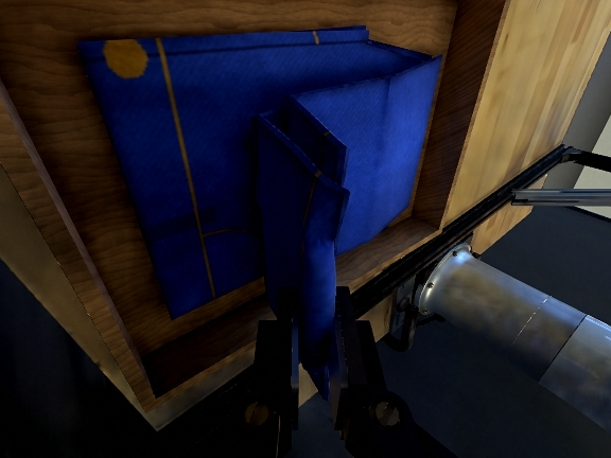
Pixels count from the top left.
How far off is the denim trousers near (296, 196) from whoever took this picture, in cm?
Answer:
Estimated at 12.4 cm.
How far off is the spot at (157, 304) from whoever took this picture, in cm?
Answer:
Estimated at 20.1 cm.
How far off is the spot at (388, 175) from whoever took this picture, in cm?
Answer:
Estimated at 24.8 cm.
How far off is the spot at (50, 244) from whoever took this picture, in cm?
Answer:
Estimated at 11.6 cm.
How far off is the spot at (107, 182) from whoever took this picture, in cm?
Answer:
Estimated at 15.1 cm.
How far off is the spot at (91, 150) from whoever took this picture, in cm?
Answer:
Estimated at 14.0 cm.
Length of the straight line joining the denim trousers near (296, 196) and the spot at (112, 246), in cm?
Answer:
Close to 11.0 cm.
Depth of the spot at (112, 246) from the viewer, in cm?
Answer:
Maybe 16.6 cm.
